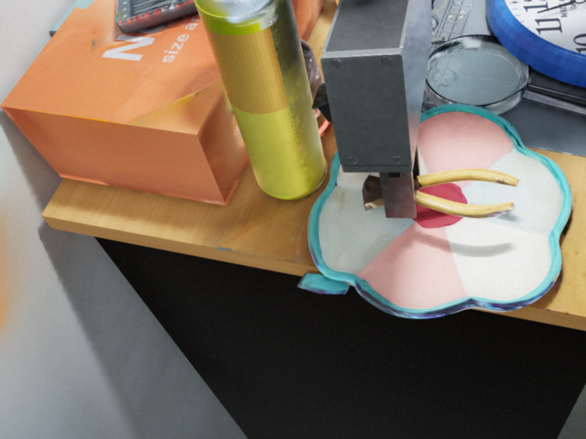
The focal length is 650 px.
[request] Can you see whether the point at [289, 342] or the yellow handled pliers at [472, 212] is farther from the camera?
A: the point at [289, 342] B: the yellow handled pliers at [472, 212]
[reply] A
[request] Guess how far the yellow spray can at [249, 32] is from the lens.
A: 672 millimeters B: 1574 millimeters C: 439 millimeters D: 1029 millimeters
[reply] C
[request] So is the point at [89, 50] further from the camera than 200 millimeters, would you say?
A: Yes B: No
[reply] A
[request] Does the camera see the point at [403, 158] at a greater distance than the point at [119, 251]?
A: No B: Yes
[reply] A
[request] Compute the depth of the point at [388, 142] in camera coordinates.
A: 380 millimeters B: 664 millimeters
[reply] A
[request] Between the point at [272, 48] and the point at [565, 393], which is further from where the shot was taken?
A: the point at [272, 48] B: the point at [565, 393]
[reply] B
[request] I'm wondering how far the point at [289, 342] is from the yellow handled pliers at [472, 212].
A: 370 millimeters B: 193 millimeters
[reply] A
